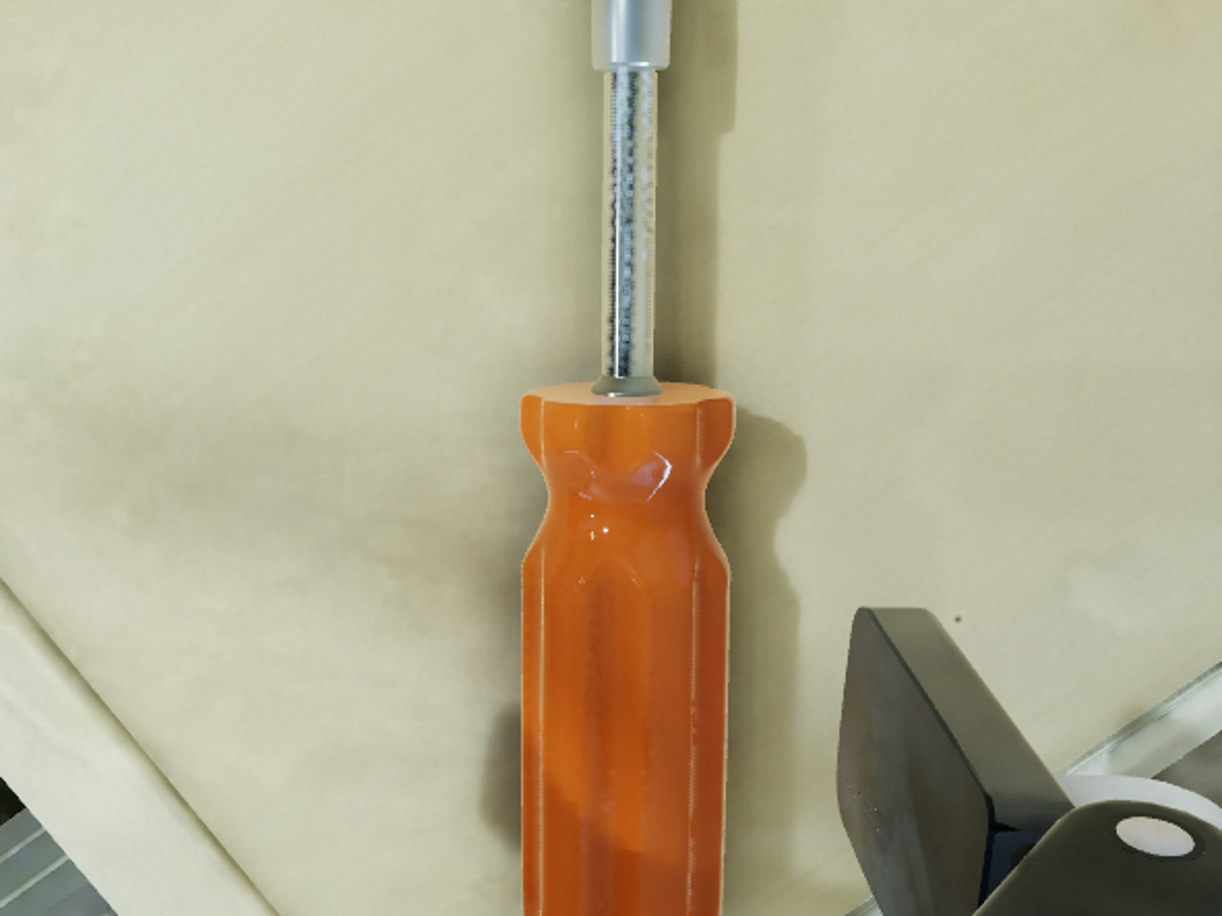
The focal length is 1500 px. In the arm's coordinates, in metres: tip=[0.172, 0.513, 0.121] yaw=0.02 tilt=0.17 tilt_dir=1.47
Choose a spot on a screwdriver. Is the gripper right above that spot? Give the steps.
Screwdriver: pixel (590, 892)
Spot straight below the gripper: (394, 509)
Offset right in the picture ≈ 0.028 m
Offset up in the picture ≈ -0.050 m
Picture right, in the arm's axes = (cos(yaw), sin(yaw)) = (cos(0.02), sin(0.02)) = (1.000, 0.020)
Picture up, in the arm's axes = (-sin(yaw), cos(yaw)) = (-0.020, 1.000)
Move = offset right × picture right + offset up × picture up = 0.028 × (1.000, 0.020) + (-0.050) × (-0.020, 1.000) = (0.029, -0.049) m
New position = tip + move = (0.172, 0.513) + (0.029, -0.049) = (0.201, 0.464) m
Distance to move = √(0.029² + (-0.049)²) = 0.057 m
Lined up (within 0.02 m)? 0.057 ≥ 0.02, so no
